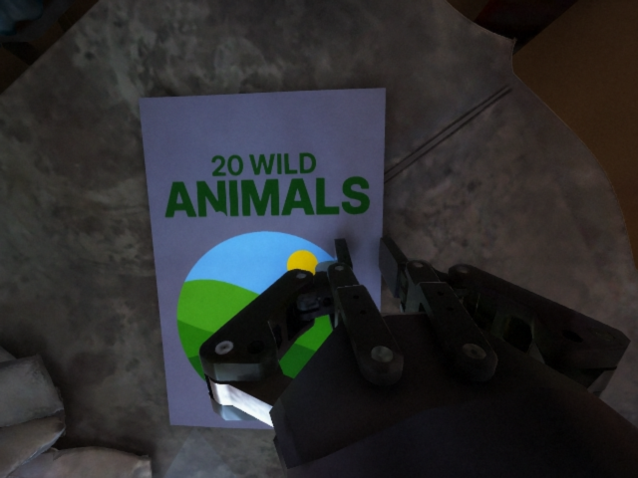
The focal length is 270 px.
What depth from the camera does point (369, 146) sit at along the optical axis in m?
0.165

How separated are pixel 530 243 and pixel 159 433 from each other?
0.300 metres

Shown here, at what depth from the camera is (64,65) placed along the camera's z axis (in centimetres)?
17.2

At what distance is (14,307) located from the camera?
0.644 ft

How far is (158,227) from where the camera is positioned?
0.177 m

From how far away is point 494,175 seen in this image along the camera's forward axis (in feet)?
0.551

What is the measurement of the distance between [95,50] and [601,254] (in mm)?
349

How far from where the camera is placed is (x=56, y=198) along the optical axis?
18.4 centimetres

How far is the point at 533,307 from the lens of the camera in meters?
0.097

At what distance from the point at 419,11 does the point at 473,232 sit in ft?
0.452

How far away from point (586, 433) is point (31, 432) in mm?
265

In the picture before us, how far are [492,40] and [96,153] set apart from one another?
26.0 cm

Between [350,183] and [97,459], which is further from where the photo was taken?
[97,459]

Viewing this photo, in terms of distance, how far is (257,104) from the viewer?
164 mm

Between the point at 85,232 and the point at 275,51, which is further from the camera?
the point at 85,232

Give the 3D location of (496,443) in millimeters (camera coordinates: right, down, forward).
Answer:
(23, 27, 35)

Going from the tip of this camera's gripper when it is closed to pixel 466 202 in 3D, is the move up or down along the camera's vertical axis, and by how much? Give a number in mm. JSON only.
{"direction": "up", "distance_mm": 32}

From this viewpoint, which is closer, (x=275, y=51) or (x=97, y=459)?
(x=275, y=51)

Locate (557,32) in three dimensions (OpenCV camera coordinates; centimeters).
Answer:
(57.4, -49.8, 64.1)

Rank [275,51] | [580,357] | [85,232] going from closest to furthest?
[580,357] → [275,51] → [85,232]

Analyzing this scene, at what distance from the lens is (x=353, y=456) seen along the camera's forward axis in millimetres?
42

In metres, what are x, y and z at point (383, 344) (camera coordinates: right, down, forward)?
(0.018, 0.030, 0.075)

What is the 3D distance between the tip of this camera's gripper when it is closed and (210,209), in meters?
0.102

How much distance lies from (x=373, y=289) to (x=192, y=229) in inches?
4.97

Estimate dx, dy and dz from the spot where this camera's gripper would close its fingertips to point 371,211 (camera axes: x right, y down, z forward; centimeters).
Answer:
(0.6, -2.6, -0.2)

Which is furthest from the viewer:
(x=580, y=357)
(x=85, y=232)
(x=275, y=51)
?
(x=85, y=232)

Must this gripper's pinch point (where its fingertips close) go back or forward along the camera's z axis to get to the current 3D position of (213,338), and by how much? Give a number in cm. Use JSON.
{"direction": "back", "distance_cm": 8.8}
